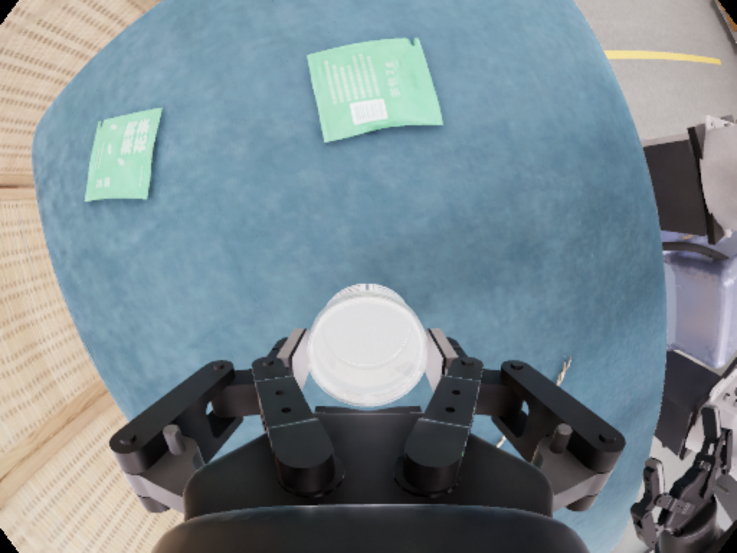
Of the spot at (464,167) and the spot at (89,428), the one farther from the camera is the spot at (89,428).
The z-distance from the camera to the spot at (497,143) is 22.8 cm.
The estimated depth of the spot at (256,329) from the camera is 25.5 cm.
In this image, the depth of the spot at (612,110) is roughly 21.8 cm.
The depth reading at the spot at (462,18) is 20.3 cm.
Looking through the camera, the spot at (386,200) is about 23.7 cm away.
